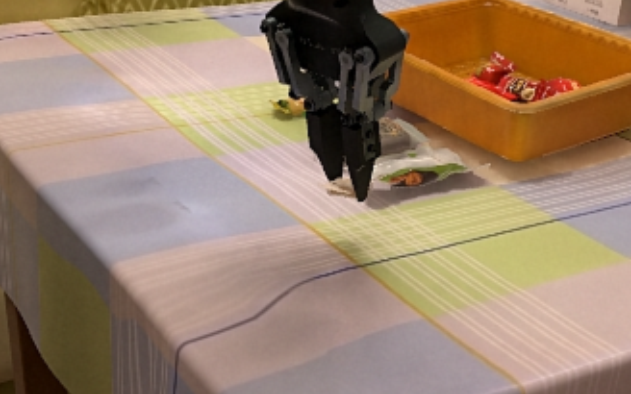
Operator: Judging by depth only, is the white snack pack at (422,172) nearer to the viewer than the spot at (126,22)?
Robot: yes
Operator: Judging by depth only, is the spot at (56,123) nearer to the viewer than the spot at (504,20)?
Robot: yes
Operator: Judging by depth only, is the spot at (456,68) nearer to the viewer than the spot at (328,344)?
Robot: no
Operator: What distance is the spot at (241,49) from the camera at (centimetres)? Digits only.
Robot: 109.8
Operator: Estimate depth: the spot at (564,29). Give it in centimetres. Digits only.
Robot: 98.7
